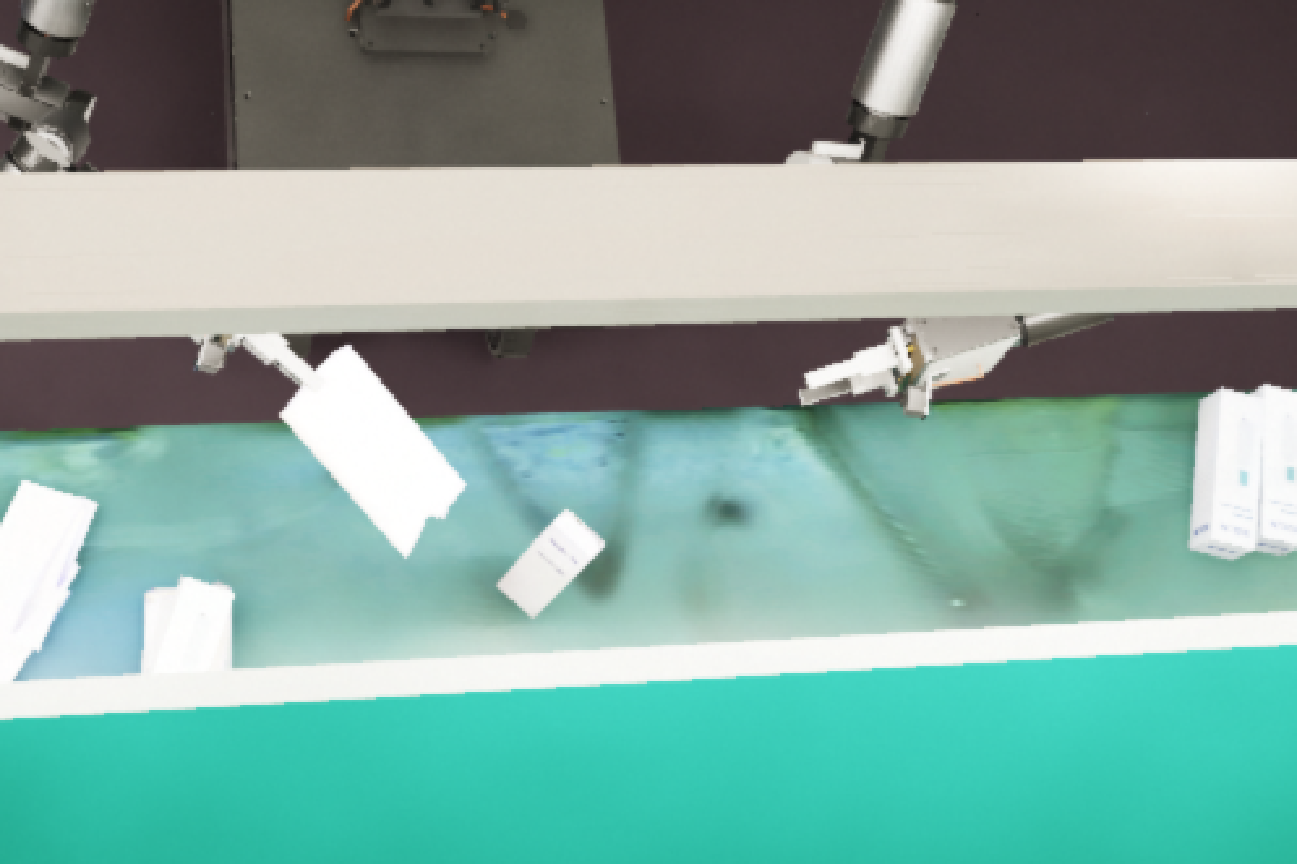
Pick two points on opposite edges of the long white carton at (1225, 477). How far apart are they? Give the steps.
True size ≈ 18.6 cm
Edges: (1221, 558), (1231, 389)
Apparent size = sqrt((1231 - 1221)^2 + (558 - 389)^2) = 169 px
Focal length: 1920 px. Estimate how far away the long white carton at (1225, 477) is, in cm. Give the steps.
Depth = focal length * true size / apparent size = 1920 * 18.6 / 169 = 211.3 cm
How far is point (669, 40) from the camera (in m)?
3.030
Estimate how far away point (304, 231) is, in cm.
103.7
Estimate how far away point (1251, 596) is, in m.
2.064
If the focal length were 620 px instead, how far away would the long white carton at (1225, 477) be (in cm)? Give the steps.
Depth = focal length * true size / apparent size = 620 * 18.6 / 169 = 68.2 cm
